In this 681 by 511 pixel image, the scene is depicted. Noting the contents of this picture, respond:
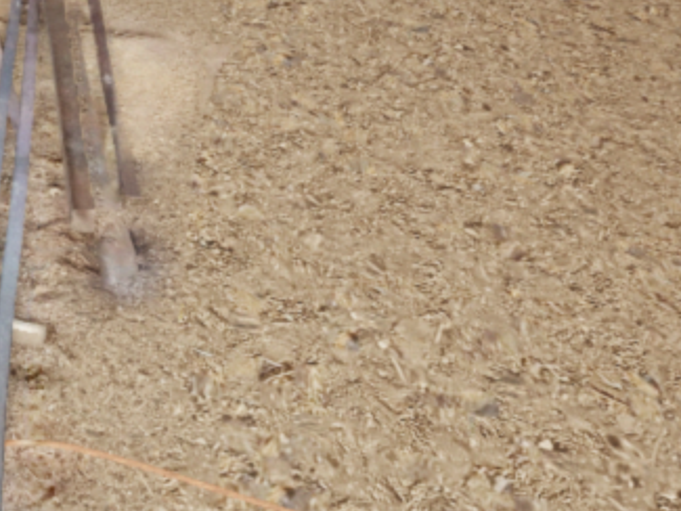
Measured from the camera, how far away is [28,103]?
260.9 centimetres

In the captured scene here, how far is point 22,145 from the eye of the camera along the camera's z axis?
2479 millimetres

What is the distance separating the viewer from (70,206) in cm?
239.4

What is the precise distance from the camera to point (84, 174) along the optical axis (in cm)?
244.3

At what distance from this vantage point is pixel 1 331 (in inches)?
81.10
